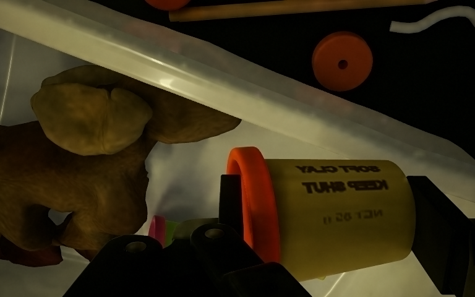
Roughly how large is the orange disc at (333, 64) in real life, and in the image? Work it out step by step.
Physical span ≈ 3.6 cm
Endpoints: (314, 74), (369, 47)
Span in pixels = √((369 - 314)² + (74 - 47)²) = 61 px
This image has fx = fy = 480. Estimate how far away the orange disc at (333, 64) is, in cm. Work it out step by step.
Depth = focal length · physical span / span in pixels = 480 · 3.6 / 61 = 28.3 cm
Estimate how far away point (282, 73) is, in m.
0.316
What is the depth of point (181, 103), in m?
0.280
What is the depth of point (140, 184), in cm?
32.1
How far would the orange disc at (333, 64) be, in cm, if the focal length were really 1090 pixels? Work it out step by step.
Depth = focal length · physical span / span in pixels = 1090 · 3.6 / 61 = 64.3 cm
